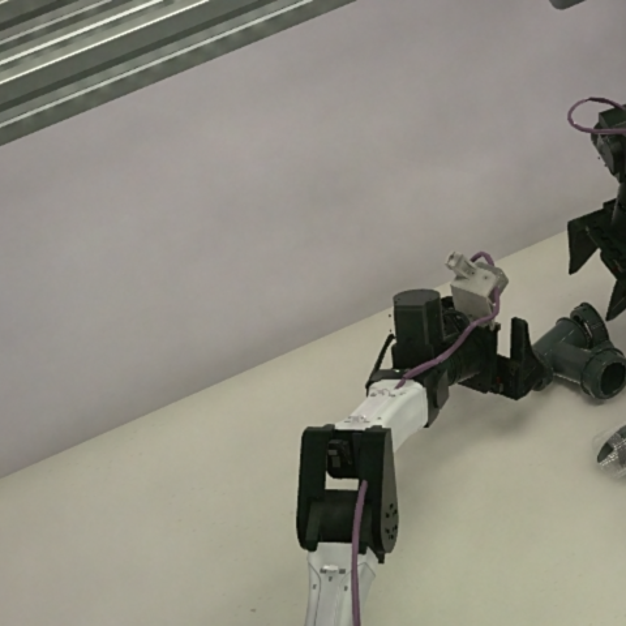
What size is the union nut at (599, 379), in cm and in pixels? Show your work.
Physical size ≈ 6.7 cm
Endpoints: (586, 393), (623, 356)
Size in the image = √((623 - 586)² + (393 - 356)²) = 52 px
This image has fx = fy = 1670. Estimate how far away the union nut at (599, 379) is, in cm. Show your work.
Distance from the camera = focal length × physical size / size in the image = 1670 × 6.7 / 52 = 215.2 cm
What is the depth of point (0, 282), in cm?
207.2
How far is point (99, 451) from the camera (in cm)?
221.9
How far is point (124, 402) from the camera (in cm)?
223.7
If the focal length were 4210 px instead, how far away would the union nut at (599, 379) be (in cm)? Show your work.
Distance from the camera = focal length × physical size / size in the image = 4210 × 6.7 / 52 = 542.4 cm
